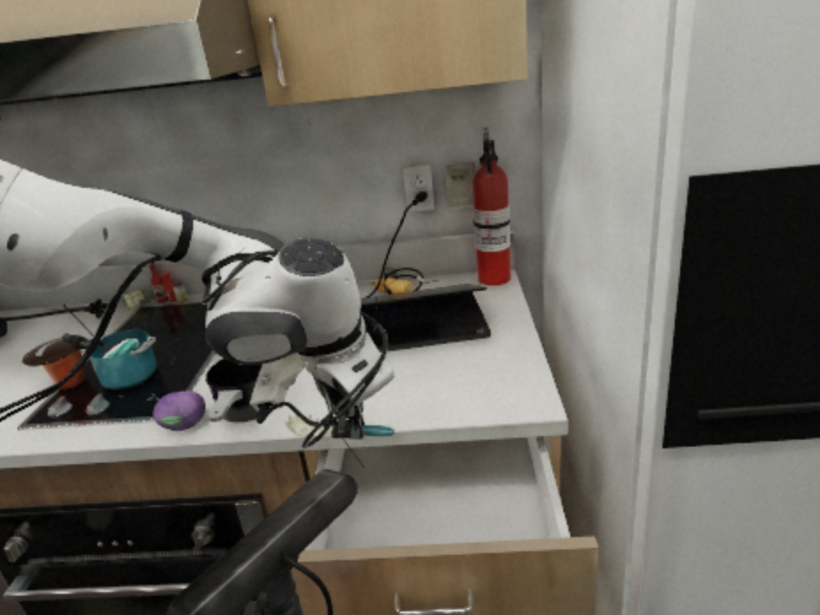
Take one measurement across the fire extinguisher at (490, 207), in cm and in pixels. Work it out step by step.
Real span ≈ 35.0 cm
Edge pixels: (489, 138), (493, 285)
Span in pixels = sqrt((493 - 489)^2 + (285 - 138)^2) = 147 px
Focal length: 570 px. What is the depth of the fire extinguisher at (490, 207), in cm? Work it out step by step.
Depth = focal length * real span / span in pixels = 570 * 35.0 / 147 = 135.7 cm
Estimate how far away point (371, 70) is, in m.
0.958
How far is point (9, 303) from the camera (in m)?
1.561
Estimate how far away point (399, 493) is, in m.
1.031
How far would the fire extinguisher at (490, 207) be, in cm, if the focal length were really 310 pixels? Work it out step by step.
Depth = focal length * real span / span in pixels = 310 * 35.0 / 147 = 73.8 cm
